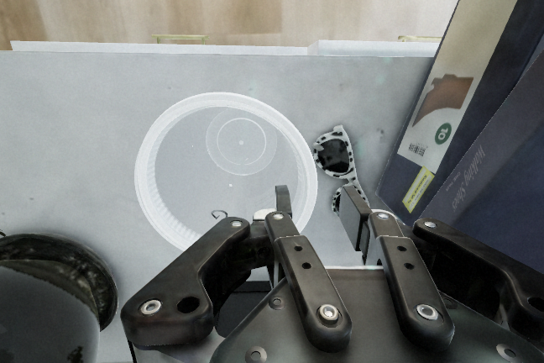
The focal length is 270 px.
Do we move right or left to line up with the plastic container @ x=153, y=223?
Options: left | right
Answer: left
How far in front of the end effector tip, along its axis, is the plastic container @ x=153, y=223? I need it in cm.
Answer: 1.5 cm
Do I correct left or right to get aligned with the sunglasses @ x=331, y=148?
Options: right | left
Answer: right
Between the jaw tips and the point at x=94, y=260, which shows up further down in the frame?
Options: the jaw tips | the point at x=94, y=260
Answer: the point at x=94, y=260
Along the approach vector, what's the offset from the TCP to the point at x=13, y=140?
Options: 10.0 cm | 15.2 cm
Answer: 15.2 cm
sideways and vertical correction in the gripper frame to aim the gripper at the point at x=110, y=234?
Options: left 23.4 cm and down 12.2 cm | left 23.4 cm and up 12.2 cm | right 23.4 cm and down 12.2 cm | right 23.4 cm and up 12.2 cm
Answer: left 23.4 cm and down 12.2 cm
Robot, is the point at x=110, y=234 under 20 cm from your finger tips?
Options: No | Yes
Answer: No
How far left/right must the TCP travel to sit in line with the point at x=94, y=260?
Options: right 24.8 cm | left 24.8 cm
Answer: left 24.8 cm
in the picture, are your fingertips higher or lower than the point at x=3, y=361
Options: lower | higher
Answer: higher
